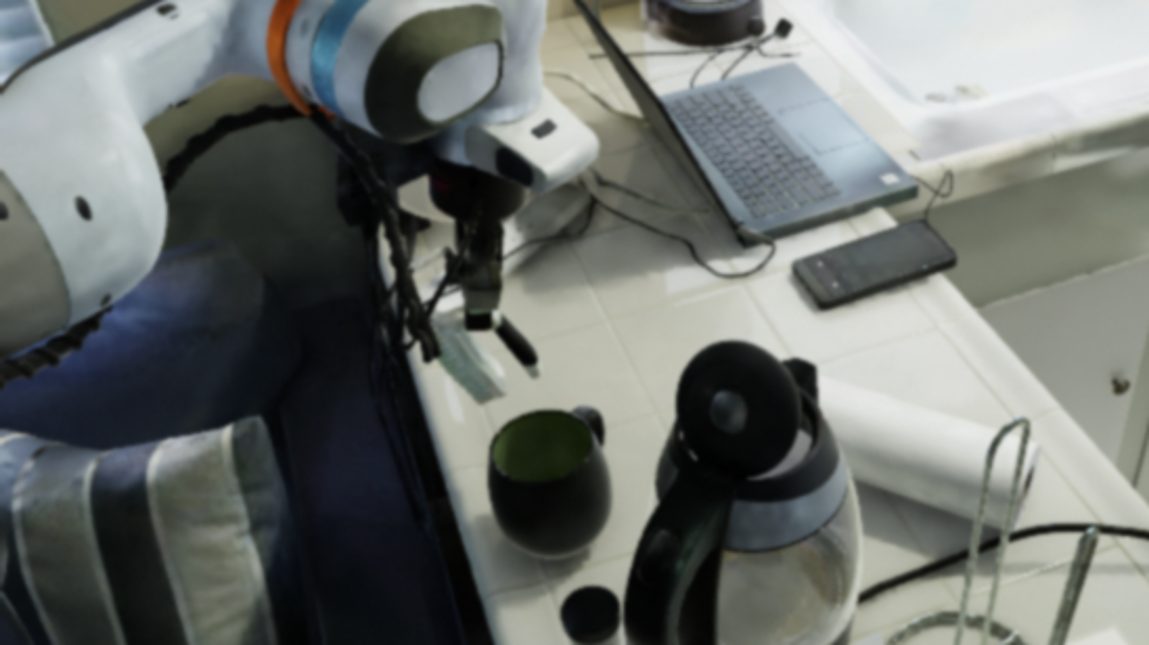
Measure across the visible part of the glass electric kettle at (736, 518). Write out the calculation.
Physical size ≈ 15.6 cm
Endpoints: (651, 496), (862, 551)
Size in the image = √((862 − 651)² + (551 − 496)²) = 218 px
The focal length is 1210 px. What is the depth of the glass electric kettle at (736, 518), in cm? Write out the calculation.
Distance from the camera = focal length × physical size ÷ size in the image = 1210 × 15.6 ÷ 218 = 86.6 cm
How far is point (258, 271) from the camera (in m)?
1.696
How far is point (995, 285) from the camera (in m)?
1.640
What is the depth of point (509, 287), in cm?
134.0
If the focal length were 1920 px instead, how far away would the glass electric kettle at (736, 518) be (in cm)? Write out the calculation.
Distance from the camera = focal length × physical size ÷ size in the image = 1920 × 15.6 ÷ 218 = 137.4 cm
